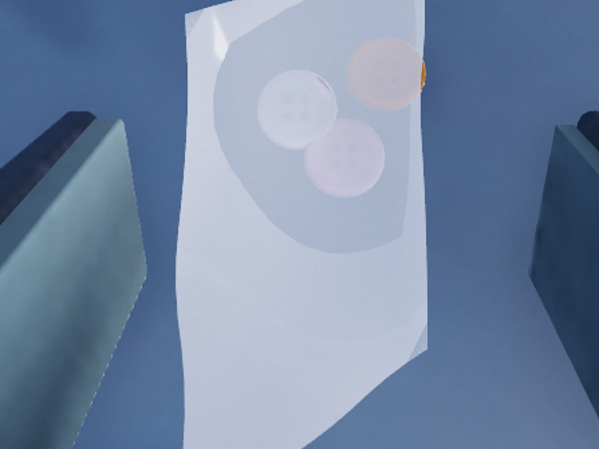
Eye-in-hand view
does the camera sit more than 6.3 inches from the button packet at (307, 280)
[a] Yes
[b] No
b
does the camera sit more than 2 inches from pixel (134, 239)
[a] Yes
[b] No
a
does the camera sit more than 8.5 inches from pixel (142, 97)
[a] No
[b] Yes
a
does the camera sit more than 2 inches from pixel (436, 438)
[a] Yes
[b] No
a
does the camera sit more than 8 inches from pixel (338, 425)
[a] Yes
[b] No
b
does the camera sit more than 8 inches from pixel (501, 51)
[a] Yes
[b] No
b
